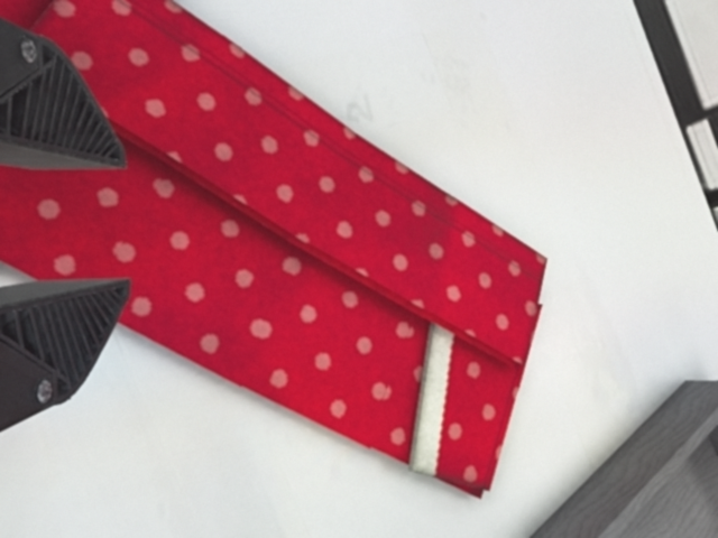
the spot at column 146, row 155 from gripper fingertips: 14.1cm
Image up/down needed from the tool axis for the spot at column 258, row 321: Down
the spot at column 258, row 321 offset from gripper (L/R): Right 1.2cm
